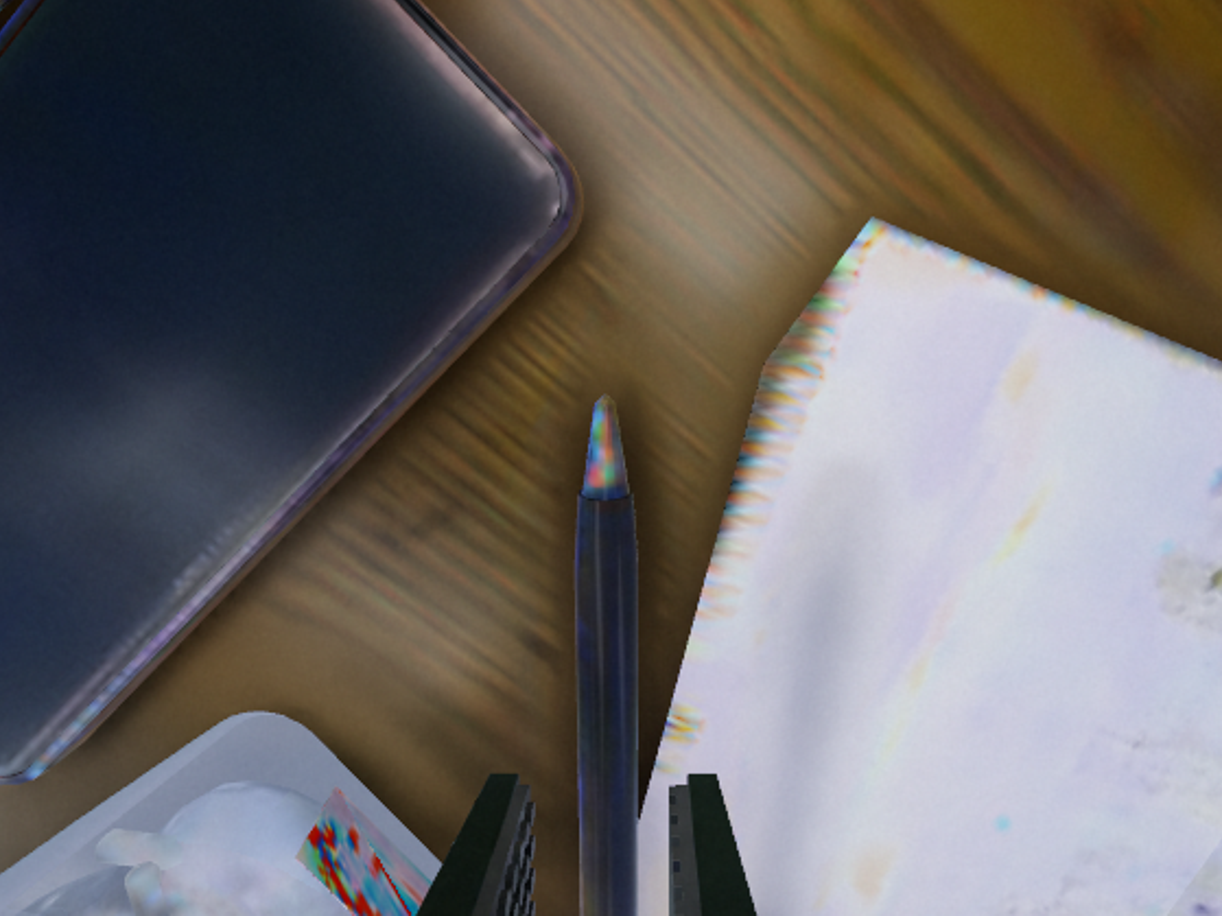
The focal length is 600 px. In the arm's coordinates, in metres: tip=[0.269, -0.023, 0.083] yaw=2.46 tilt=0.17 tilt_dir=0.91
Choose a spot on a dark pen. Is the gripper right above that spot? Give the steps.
Dark pen: at (611, 748)
Spot straight below the gripper: (609, 755)
Error right in the image ≈ 0.000 m
Error up in the image ≈ 0.001 m
Image right, in the arm's axes = (cos(yaw), sin(yaw)) = (cos(2.46), sin(2.46)) = (-0.777, 0.630)
Image up, in the arm's axes = (-sin(yaw), cos(yaw)) = (-0.630, -0.777)
Move = error right × image right + error up × image up = 0.000 × (-0.777, 0.630) + 0.001 × (-0.630, -0.777) = (-0.001, -0.001) m
Goal = tip + move = (0.269, -0.023) + (-0.001, -0.001) = (0.268, -0.024) m
Length of the move = √((-0.001)² + (-0.001)²) = 0.001 m
Lined up (within 0.02 m)? 0.001 < 0.02, so yes
